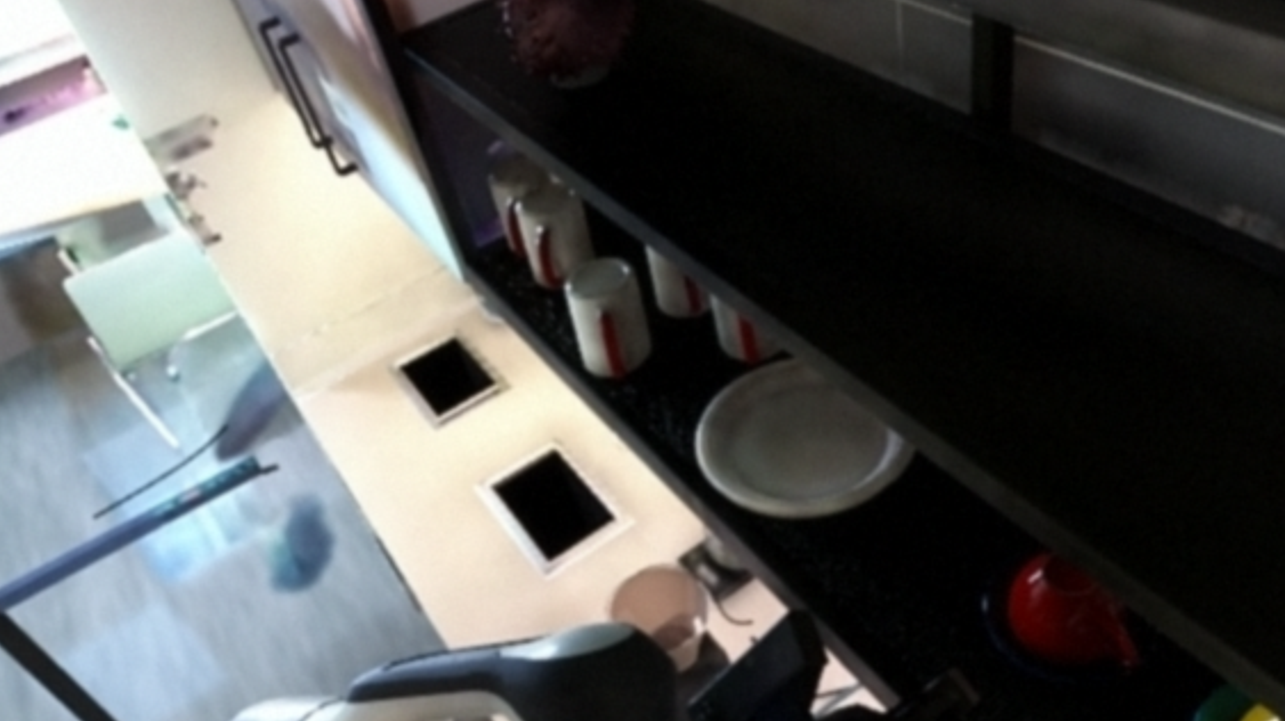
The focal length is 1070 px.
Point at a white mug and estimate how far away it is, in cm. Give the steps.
Position in the image: (608, 284)
Edge pixels: (575, 326), (643, 309)
Span in the image = √((643 − 575)² + (326 − 309)²) = 70 px
Real span ≈ 7.9 cm
Depth = focal length × real span ÷ span in the image = 1070 × 7.9 ÷ 70 = 120.8 cm
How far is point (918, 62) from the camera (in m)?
0.983
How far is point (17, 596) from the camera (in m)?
1.400
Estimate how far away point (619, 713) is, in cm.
60.4
